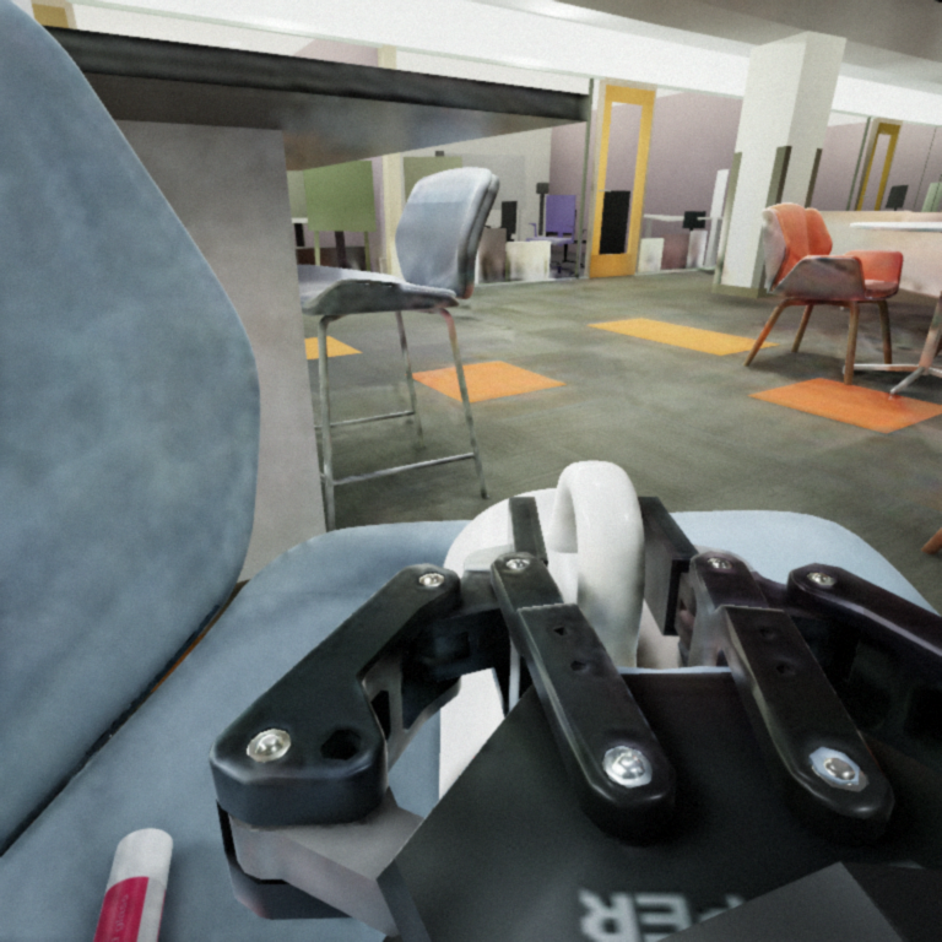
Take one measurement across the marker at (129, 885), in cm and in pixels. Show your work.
Actual size ~ 1.7 cm
Opposite edges: (108, 882), (165, 892)
Size in the image = sqrt((165 - 108)**2 + (892 - 882)**2) = 58 px
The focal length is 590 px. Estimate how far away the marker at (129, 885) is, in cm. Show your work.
Depth = focal length * actual size / size in the image = 590 * 1.7 / 58 = 17.3 cm
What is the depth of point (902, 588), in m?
0.30
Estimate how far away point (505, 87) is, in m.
0.79
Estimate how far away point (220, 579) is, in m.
0.33
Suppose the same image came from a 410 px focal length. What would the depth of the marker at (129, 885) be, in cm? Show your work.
Depth = focal length * actual size / size in the image = 410 * 1.7 / 58 = 12.0 cm
